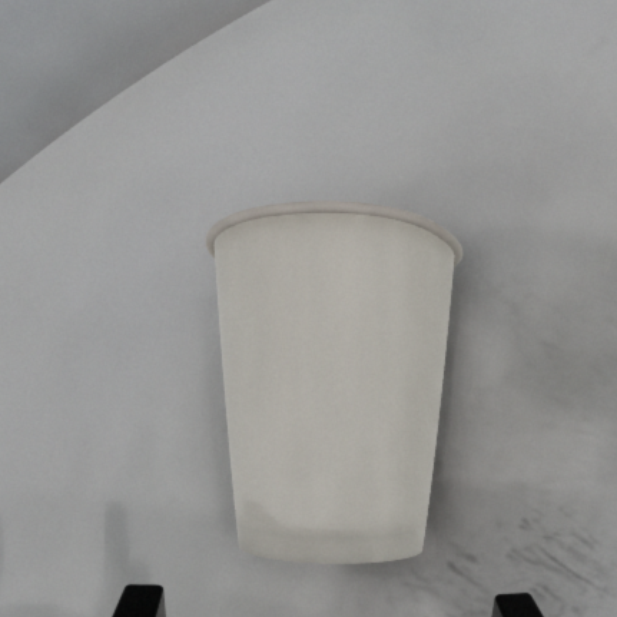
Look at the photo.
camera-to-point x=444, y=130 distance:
225 mm
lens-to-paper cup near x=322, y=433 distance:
146 mm
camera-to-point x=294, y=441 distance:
148 mm
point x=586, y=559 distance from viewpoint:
164 mm
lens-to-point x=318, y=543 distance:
144 mm
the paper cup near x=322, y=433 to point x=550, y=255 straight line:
100 mm
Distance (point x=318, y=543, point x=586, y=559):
81 mm
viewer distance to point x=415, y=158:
226 mm
